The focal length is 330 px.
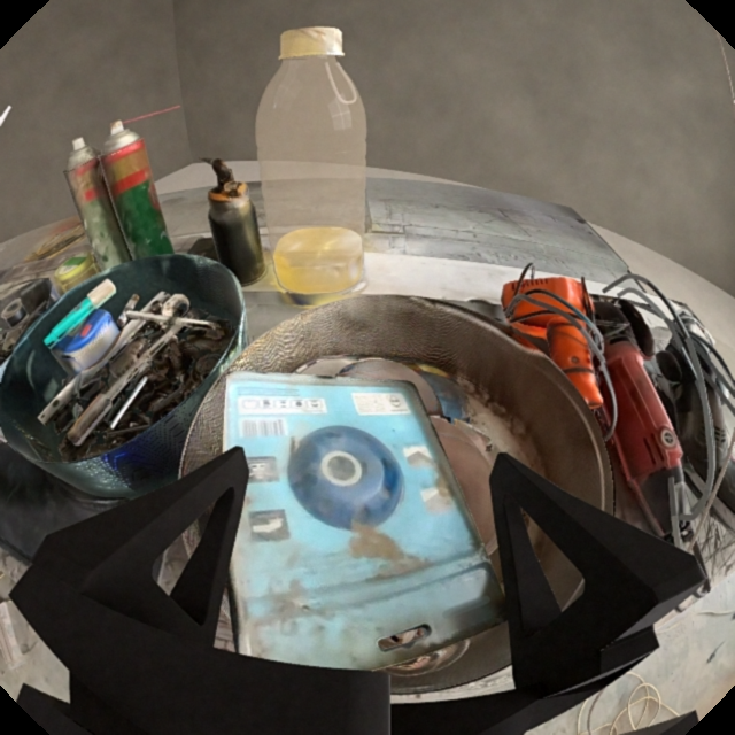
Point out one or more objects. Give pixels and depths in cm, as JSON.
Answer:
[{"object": "grey rectangular slab", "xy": [519, 230], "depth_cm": 56.7}, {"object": "blue tape measure", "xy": [92, 335], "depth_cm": 28.3}]

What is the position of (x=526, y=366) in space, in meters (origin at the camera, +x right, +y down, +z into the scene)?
(0.135, 0.000, 0.263)

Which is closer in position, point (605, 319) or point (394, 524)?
point (394, 524)

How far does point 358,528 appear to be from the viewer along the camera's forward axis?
175 millimetres

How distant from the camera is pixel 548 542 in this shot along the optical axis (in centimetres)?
21.7

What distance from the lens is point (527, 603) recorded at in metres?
0.074

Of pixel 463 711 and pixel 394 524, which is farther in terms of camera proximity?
pixel 394 524

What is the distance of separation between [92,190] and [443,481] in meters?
0.538

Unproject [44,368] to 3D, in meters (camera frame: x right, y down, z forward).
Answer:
(-0.387, 0.001, 0.267)

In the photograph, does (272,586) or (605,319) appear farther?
(605,319)

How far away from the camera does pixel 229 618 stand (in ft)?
0.421

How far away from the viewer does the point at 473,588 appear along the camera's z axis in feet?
0.531

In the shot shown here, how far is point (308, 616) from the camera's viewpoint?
129 millimetres

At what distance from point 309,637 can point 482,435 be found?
0.205 metres

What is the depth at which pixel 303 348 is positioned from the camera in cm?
30.0

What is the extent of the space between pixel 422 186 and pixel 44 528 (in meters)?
0.876

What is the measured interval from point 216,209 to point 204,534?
1.192 feet

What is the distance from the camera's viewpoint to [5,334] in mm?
327
